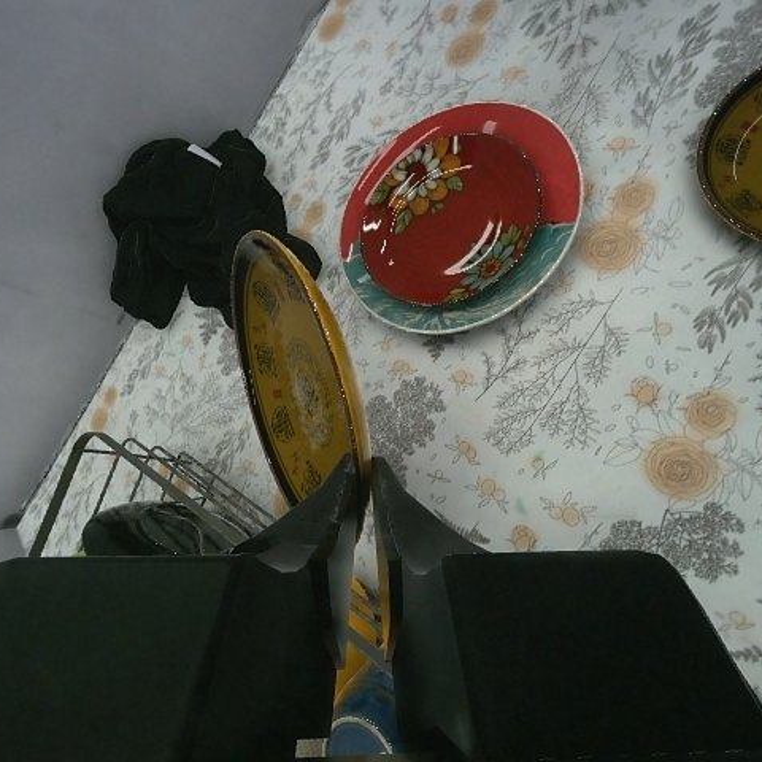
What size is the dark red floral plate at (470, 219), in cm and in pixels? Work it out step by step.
Actual span ≈ 15.9 cm
Edge pixels: (381, 290), (520, 151)
Apparent span = sqrt((520 - 381)^2 + (290 - 151)^2) = 197 px
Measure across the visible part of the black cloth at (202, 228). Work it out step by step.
Actual span ≈ 24.4 cm
Edge pixels: (112, 277), (276, 189)
Apparent span = sqrt((276 - 112)^2 + (277 - 189)^2) = 186 px
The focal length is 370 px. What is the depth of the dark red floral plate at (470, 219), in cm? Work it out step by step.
Depth = focal length * actual span / apparent span = 370 * 15.9 / 197 = 29.9 cm
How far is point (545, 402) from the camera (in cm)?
29.5
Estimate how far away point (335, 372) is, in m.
0.115
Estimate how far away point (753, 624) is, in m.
0.226
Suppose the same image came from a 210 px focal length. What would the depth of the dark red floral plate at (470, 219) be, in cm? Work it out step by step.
Depth = focal length * actual span / apparent span = 210 * 15.9 / 197 = 16.9 cm
